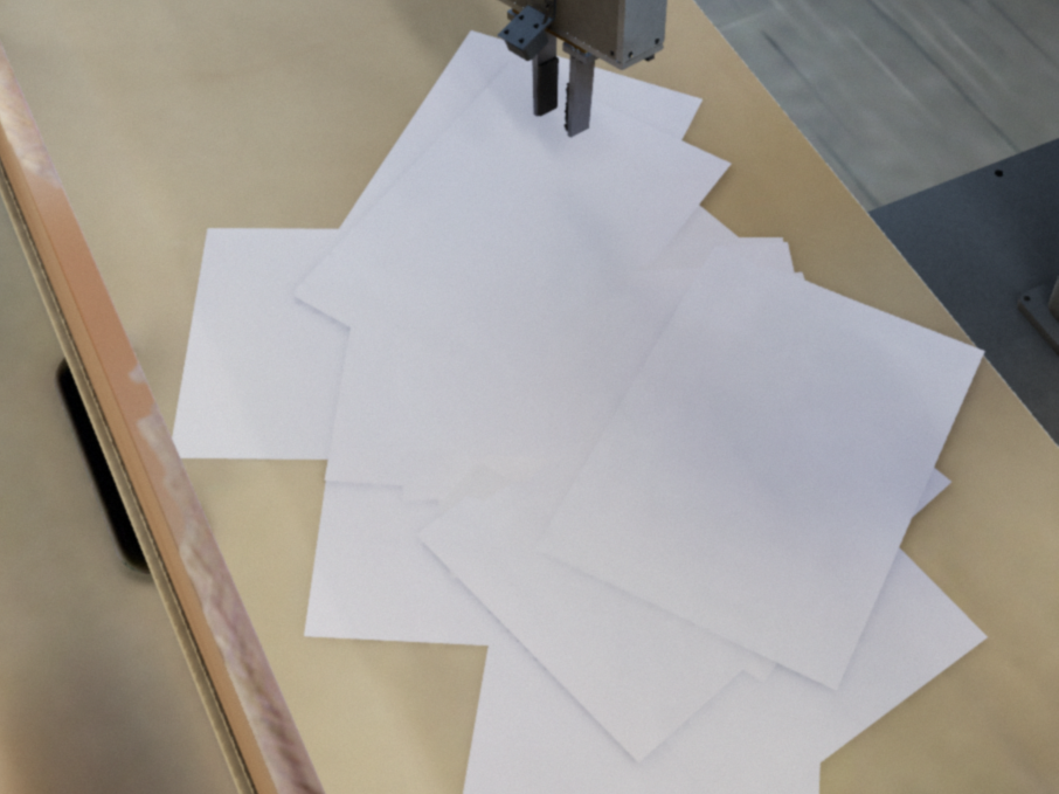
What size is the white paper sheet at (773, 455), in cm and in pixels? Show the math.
Actual size ≈ 20.9 cm
Endpoints: (630, 388), (910, 520)
Size in pixels = √((910 − 630)² + (520 − 388)²) = 310 px
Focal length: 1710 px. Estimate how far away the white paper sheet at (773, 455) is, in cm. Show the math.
Distance = focal length × actual size ÷ size in pixels = 1710 × 20.9 ÷ 310 = 115.3 cm
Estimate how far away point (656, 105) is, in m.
1.401
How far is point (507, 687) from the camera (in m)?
1.070
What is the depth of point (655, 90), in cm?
141.2
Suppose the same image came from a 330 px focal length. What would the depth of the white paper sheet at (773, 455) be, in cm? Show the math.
Distance = focal length × actual size ÷ size in pixels = 330 × 20.9 ÷ 310 = 22.2 cm
